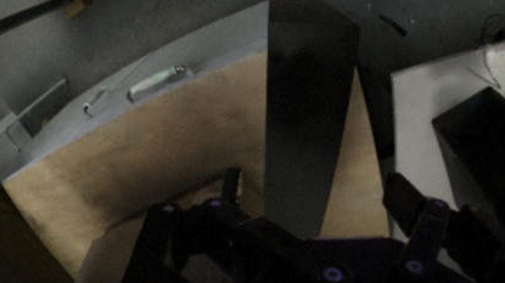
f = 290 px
How far ahead along the tool axis is the surface at (275, 168) from the TCP in centimetres? Number only.
6.9
Along the approach axis only, how far from the fingertips to the surface at (332, 159) in centimetres? Number only.
6.5
How far away from the fingertips is the surface at (106, 153) in centimetres? Number only.
40.7
how much left or right till im lined up with the surface at (275, 168)
Answer in centimetres.
left: 1.9
